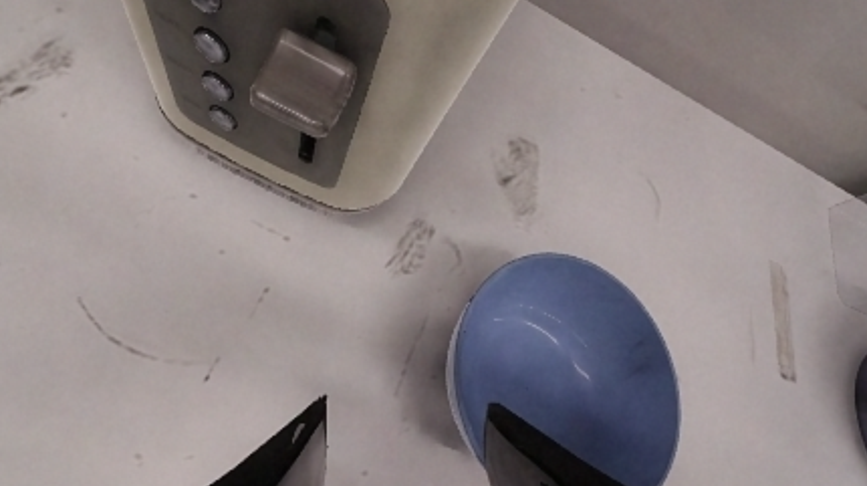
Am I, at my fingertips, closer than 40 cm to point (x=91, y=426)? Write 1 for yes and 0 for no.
1
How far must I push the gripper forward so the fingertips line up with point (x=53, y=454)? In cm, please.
5.0
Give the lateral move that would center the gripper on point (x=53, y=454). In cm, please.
15.6 to the left
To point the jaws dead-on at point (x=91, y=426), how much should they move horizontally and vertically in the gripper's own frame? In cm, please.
14.3 to the left / 4.2 down
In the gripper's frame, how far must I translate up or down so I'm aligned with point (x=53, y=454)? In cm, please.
5.1 down
